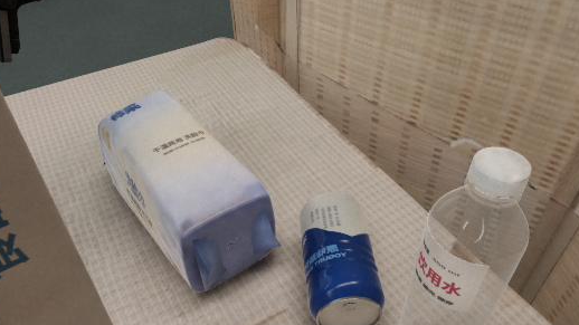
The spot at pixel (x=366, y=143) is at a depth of 88.4 centimeters.
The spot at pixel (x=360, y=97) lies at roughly 83.9 centimeters from the camera.
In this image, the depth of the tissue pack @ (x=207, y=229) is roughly 38.8 centimeters.
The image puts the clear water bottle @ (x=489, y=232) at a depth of 27.3 centimeters.
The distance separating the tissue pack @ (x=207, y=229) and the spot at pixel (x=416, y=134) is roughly 51.7 centimeters.
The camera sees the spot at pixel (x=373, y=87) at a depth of 81.1 centimeters.
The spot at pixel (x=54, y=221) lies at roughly 23.9 centimeters from the camera.
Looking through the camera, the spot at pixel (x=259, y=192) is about 40.7 centimeters away.
